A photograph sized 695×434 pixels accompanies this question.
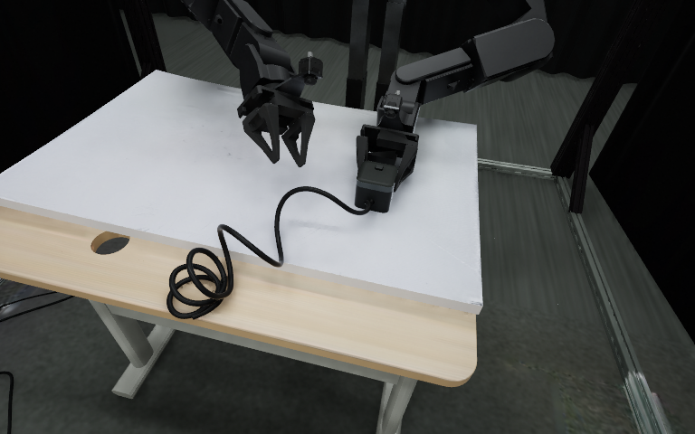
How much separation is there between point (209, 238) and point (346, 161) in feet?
0.974

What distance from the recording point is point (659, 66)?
1492mm

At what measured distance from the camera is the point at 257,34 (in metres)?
0.616

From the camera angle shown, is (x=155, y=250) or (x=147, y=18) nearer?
(x=155, y=250)

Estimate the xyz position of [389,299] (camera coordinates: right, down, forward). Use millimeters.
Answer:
(59, 115, 539)

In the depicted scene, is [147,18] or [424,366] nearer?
[424,366]

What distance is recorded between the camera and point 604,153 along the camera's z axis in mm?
1776

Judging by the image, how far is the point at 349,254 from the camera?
1.867 ft

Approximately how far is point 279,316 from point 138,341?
71.1cm

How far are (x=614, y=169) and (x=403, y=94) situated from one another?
4.787 feet

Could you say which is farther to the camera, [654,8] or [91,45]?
[91,45]

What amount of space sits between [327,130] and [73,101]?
1.498 metres

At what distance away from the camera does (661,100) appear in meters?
1.448

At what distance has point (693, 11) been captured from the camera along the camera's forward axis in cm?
135.7

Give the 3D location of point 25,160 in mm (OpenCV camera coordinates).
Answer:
(-567, -100, 682)

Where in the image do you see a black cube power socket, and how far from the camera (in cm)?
(377, 175), 62.0 cm

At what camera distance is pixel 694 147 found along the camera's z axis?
4.247 ft

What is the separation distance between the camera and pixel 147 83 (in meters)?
0.917
